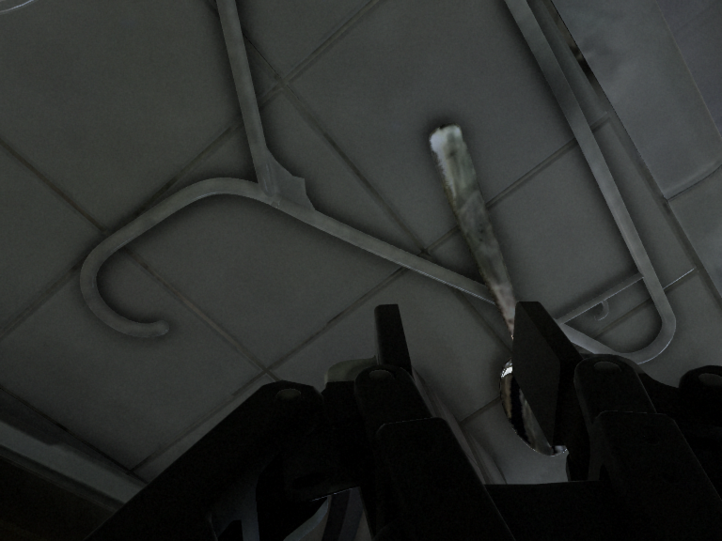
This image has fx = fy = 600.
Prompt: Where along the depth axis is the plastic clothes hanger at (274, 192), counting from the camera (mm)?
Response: 284 mm.

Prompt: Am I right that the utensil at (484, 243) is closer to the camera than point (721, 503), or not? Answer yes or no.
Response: No.

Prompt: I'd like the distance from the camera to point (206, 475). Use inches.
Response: 3.6 in.

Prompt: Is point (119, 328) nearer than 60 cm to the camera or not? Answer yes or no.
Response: Yes.

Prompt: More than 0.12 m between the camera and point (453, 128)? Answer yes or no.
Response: Yes.

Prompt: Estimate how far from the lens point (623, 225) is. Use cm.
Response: 31.1 cm.

